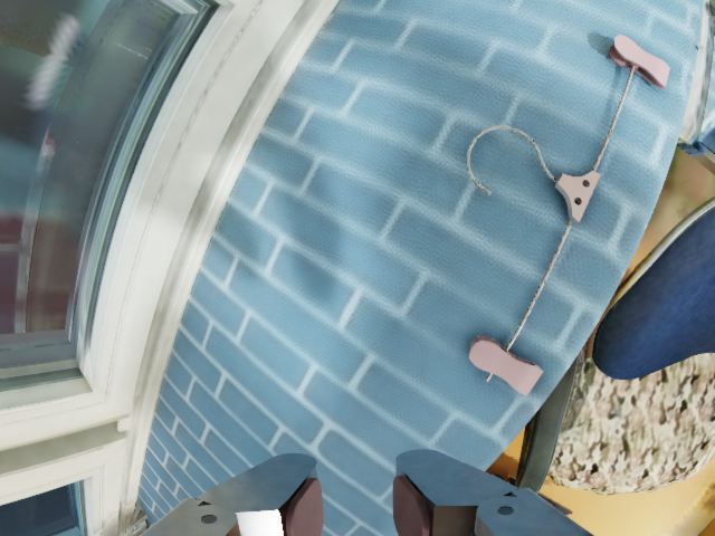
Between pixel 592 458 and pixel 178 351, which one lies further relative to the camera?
pixel 592 458

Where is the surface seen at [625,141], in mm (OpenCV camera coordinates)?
(188, -89, 182)

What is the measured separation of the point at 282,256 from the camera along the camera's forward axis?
28.9 centimetres

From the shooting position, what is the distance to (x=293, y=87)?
288 mm

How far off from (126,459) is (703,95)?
3.207 feet

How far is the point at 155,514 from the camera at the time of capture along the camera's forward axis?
1.314ft

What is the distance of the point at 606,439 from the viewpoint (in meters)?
0.515

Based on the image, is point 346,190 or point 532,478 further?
point 532,478

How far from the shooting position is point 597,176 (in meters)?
0.182

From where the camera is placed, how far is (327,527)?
0.896 ft

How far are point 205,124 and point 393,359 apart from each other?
0.791 ft

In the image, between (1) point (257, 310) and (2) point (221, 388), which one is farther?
(2) point (221, 388)

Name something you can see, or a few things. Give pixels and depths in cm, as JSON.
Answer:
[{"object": "pale pink clothes hanger", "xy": [635, 57], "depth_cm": 16.1}]

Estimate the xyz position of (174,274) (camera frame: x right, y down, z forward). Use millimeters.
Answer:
(-188, 6, 324)

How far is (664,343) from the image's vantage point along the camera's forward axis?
12.17 inches

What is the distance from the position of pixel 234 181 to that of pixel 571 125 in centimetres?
29.1

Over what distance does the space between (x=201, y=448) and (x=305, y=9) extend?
1.580 ft

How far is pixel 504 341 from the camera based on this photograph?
8.60 inches
